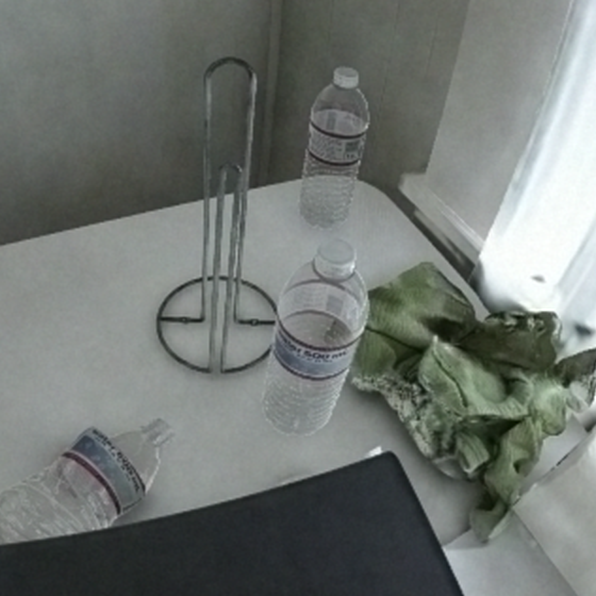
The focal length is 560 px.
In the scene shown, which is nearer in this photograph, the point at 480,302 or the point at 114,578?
the point at 114,578

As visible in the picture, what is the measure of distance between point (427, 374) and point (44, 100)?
0.82 m

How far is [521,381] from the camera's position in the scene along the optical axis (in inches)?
18.33

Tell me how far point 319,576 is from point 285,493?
0.133ft

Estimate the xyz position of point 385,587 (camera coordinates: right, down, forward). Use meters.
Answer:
(0.041, 0.119, 0.209)

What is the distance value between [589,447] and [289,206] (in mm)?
459

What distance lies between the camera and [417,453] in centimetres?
48.5

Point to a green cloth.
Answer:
(504, 397)

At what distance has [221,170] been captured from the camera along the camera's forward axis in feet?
1.11

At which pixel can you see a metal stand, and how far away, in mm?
(227, 314), 444 mm

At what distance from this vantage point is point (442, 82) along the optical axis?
712 millimetres

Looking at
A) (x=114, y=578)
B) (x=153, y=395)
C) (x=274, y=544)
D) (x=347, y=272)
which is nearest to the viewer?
(x=114, y=578)

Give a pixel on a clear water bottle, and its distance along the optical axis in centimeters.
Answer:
[310, 357], 38.6 centimeters

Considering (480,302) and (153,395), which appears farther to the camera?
(480,302)

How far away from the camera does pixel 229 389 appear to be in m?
0.50

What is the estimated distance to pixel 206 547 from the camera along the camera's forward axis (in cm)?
21.0

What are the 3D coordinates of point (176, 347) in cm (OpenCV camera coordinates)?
(-11.6, 4.9, 52.6)

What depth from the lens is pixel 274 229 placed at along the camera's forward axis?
662mm

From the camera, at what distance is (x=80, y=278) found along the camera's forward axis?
0.57m

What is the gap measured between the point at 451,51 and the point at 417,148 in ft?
0.55
